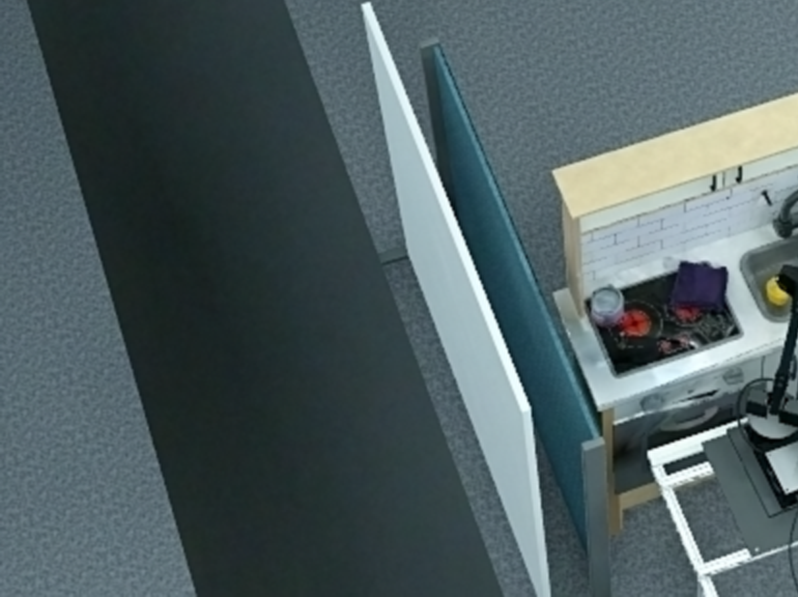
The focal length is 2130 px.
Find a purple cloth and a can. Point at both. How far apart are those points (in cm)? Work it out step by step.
Purple cloth: pixel (694, 284), depth ≈ 425.8 cm
Can: pixel (611, 315), depth ≈ 418.3 cm
Gap across the image ≈ 17.6 cm
Depth gap = 425.8 − 418.3 = 7.5 cm
Distance = √(gap across the image² + depth gap²) = √(17.6² + 7.5²) = 19.1 cm
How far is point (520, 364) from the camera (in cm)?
470.6
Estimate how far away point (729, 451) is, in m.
4.097
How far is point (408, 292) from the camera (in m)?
5.011
